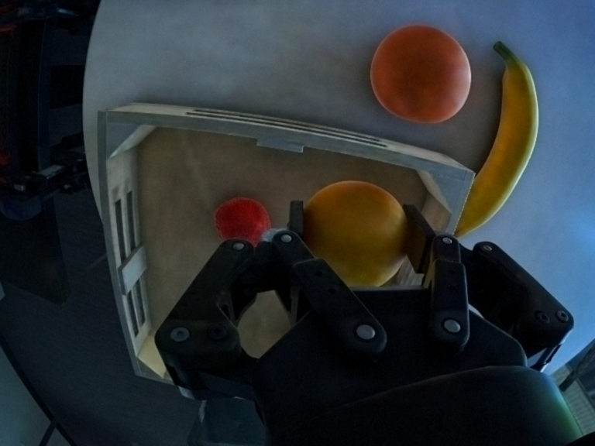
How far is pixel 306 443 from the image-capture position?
4.3cm

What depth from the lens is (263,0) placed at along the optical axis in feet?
0.652

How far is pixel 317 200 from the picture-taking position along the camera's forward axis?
0.517 ft

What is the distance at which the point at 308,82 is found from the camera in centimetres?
22.8

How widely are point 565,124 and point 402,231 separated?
10.50 inches

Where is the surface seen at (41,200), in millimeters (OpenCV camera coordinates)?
(-294, -26, 270)

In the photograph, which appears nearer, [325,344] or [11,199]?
[325,344]

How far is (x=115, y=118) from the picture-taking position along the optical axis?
18.6cm

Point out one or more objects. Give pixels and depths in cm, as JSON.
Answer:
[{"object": "orange fruit", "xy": [410, 78], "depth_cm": 16.5}, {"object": "yellow banana", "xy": [519, 149], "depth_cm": 20.7}]

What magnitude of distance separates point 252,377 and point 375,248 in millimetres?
86

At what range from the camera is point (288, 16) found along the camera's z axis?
0.672ft

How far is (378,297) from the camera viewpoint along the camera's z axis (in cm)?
9.6

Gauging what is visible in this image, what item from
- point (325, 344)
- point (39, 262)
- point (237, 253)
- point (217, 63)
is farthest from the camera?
point (39, 262)

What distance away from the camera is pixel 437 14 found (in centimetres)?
19.8

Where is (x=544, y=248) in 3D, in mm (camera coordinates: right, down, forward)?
(300, 31, 292)

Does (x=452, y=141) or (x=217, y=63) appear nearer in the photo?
(x=217, y=63)

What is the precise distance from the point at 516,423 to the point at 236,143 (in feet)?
0.813

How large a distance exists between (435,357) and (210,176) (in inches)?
8.99
